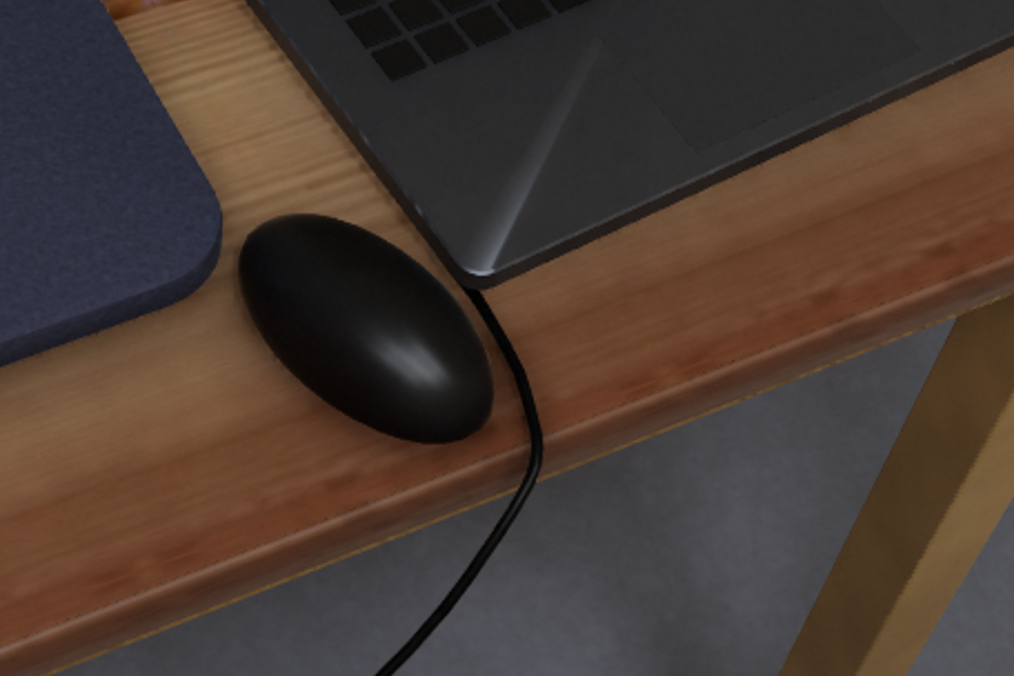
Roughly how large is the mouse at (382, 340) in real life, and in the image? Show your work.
True size: about 10.6 cm
Edge pixels: (247, 235), (486, 421)
Size in pixels = sqrt((486 - 247)^2 + (421 - 235)^2) = 303 px
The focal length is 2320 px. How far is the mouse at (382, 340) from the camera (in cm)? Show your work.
Distance from the camera = focal length * true size / size in pixels = 2320 * 10.6 / 303 = 81.2 cm
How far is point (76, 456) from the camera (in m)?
0.762
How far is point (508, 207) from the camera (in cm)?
82.5
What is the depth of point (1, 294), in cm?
77.4
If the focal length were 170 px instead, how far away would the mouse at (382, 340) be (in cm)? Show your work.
Distance from the camera = focal length * true size / size in pixels = 170 * 10.6 / 303 = 5.9 cm
